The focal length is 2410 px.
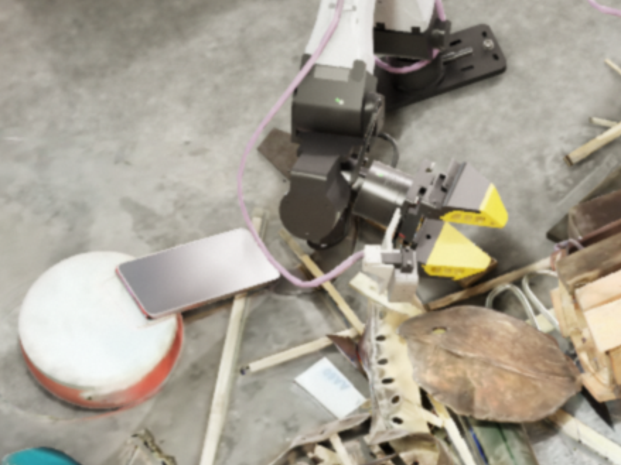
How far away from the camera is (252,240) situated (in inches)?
104.33

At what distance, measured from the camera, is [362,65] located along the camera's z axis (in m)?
2.33

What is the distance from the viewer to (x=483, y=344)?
2510 mm

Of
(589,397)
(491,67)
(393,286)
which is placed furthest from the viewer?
(491,67)

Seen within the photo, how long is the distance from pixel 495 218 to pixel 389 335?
240mm

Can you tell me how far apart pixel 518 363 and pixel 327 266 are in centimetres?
26.1

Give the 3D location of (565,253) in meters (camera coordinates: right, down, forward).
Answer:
(0.259, 0.022, 2.457)

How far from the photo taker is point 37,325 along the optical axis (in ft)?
8.43

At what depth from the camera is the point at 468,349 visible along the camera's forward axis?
2.49 meters

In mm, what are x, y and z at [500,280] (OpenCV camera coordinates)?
(204, 52, 2599)

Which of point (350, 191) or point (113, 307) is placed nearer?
point (350, 191)

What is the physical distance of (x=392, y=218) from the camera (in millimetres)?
2350

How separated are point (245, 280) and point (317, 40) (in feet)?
1.19

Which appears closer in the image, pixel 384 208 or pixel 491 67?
pixel 384 208

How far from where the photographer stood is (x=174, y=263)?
8.501 ft

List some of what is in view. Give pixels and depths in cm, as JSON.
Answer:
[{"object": "small red drum", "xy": [101, 324], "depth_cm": 255.9}, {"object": "phone", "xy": [159, 273], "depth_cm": 257.5}]

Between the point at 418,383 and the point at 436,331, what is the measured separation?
0.13 meters

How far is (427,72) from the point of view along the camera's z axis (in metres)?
2.71
